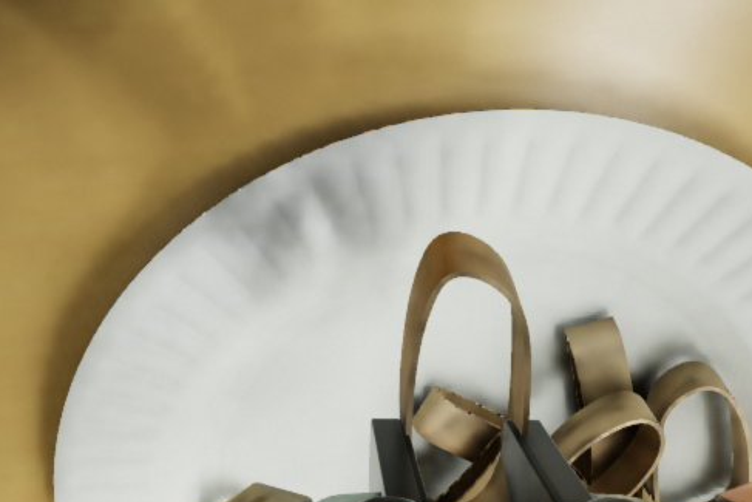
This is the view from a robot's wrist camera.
distance camera to the rubber bands located at <677, 379> (millimeters): 222
